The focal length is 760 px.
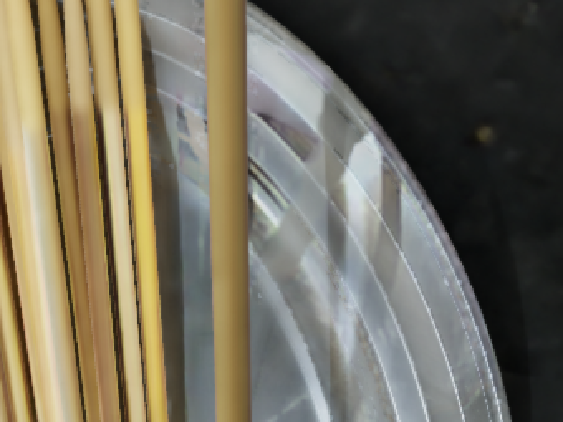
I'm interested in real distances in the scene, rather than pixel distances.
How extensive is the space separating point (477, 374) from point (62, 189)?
0.099 m

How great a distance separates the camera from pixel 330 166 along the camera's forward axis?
0.512 ft

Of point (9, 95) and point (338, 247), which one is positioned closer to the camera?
point (9, 95)

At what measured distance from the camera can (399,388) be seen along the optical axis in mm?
179

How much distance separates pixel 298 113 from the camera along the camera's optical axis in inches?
5.92

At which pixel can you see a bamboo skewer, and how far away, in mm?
(230, 37), 74 mm

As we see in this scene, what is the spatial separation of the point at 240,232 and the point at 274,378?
0.117m

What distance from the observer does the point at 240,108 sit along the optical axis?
0.250ft

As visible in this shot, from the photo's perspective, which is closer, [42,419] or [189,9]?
[189,9]

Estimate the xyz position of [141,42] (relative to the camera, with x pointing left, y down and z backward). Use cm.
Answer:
(2.8, -3.4, -14.9)

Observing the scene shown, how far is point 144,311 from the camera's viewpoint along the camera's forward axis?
0.163 m

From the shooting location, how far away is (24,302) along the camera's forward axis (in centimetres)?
15.6

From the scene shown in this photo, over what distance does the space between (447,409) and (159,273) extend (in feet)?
0.241

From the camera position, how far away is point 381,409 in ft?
0.602

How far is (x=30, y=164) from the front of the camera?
144 mm

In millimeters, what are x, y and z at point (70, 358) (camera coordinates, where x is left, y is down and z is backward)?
(45, 32, -160)

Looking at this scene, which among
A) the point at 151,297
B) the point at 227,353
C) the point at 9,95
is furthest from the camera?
the point at 151,297

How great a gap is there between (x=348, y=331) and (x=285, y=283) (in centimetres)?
1.8
